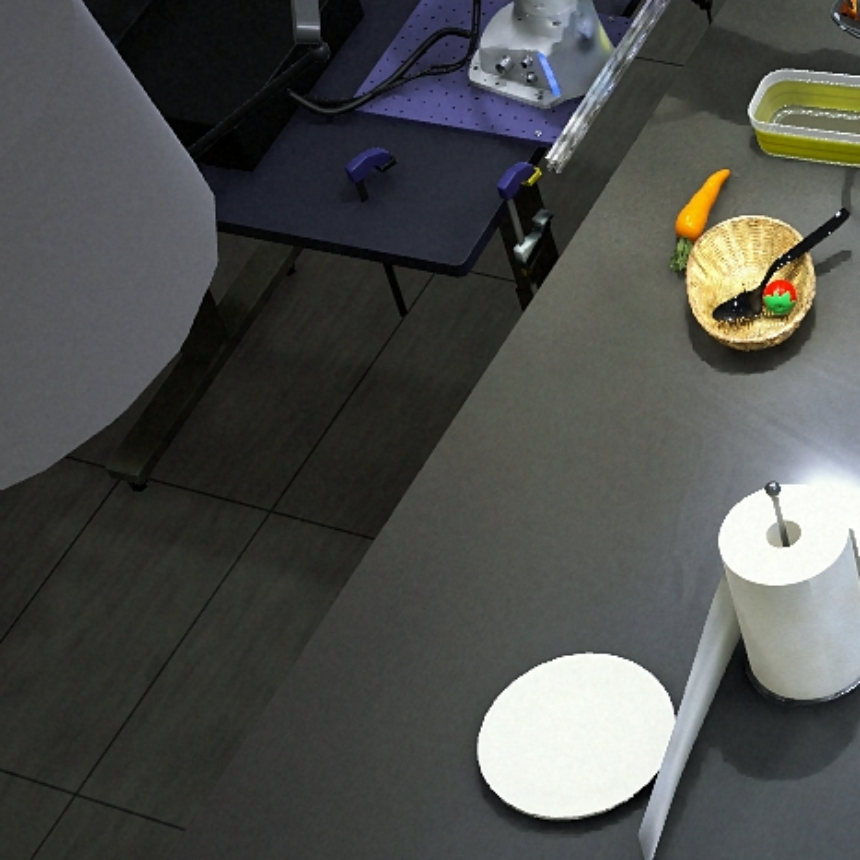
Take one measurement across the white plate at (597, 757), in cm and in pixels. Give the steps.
Real span ~ 22.9 cm
Opposite edges: (480, 767), (671, 703)
Span in the image = sqrt((671 - 480)**2 + (767 - 703)**2) = 201 px
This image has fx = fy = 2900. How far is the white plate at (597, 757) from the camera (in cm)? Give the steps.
Distance from the camera = focal length * real span / span in the image = 2900 * 22.9 / 201 = 330.4 cm
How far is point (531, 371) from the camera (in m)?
3.736
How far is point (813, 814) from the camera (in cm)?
319.5
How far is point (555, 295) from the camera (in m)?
3.823
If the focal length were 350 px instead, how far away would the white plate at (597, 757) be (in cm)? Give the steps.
Distance from the camera = focal length * real span / span in the image = 350 * 22.9 / 201 = 39.9 cm
